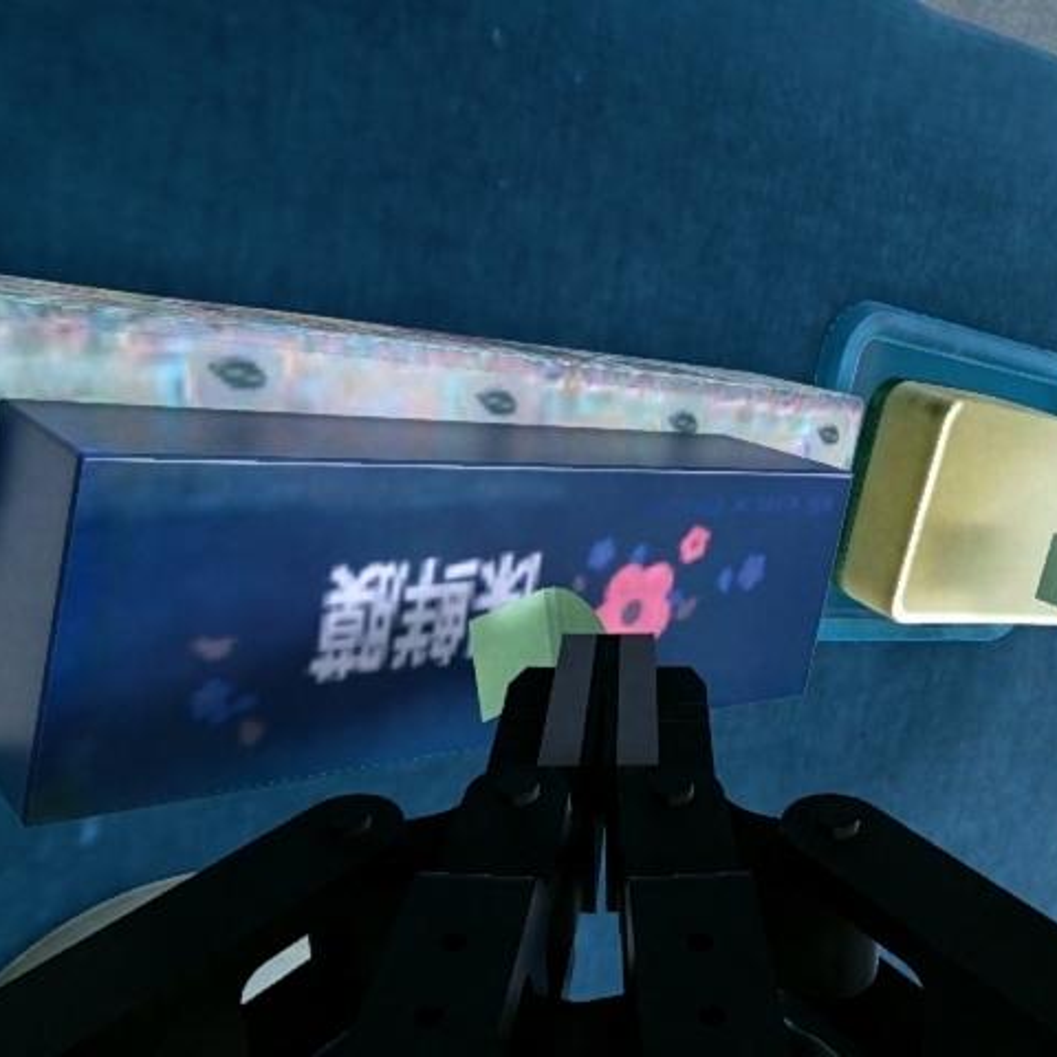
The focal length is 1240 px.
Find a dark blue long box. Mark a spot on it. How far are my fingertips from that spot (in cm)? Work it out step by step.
Where the fingertips would meet: at (608, 712), depth ~ 18.0 cm
Dark blue long box: at (289, 573), depth ~ 19.0 cm
Ahead = object depth - fingertip depth = 19.0 - 18.0 = 1.0 cm
Right of the fingertips ~ -4.9 cm
Down from the fingertips ~ -2.0 cm
Straight-line distance = sqrt(ahead**2 + right**2 + down**2) = sqrt(1.0**2 + (-4.9)**2 + (-2.0)**2) = 5.4 cm
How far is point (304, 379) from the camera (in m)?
0.230
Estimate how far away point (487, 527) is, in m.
0.212
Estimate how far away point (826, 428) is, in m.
0.328
